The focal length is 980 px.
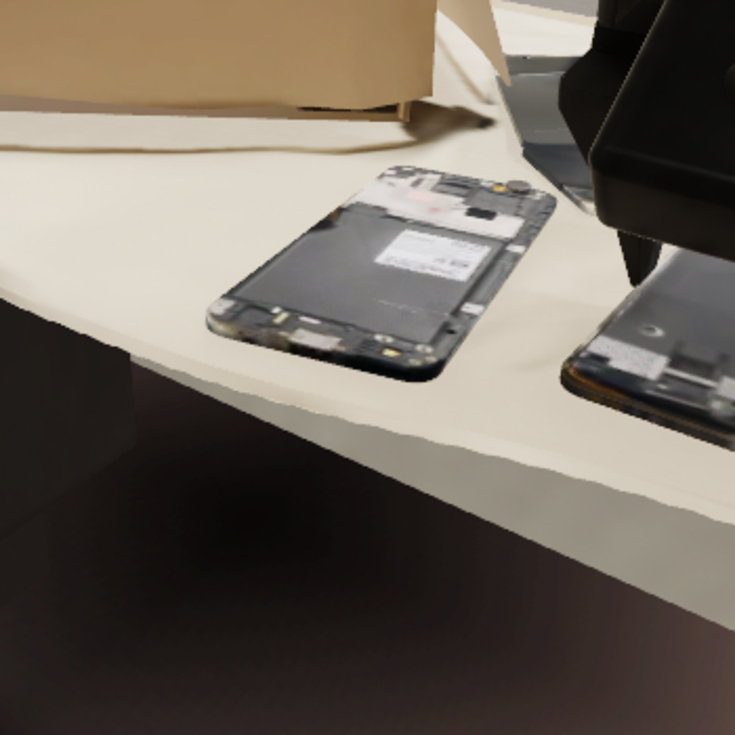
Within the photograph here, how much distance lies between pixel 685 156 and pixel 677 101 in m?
0.01

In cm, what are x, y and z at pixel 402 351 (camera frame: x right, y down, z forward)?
(1.0, -0.4, 27.5)

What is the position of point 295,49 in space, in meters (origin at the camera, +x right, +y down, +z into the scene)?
(-0.029, -0.127, 0.404)

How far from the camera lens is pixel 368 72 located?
413mm

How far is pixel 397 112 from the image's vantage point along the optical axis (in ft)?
1.51

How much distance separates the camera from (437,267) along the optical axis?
12.68 inches

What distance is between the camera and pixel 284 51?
0.40 metres

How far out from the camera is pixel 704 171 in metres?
0.16

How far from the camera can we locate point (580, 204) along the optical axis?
38.4cm

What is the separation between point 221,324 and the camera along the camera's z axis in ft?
0.93

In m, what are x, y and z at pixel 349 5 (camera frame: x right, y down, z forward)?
(-0.007, -0.144, 0.405)

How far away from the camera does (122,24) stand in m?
0.39

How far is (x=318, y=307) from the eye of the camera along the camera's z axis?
0.965 feet
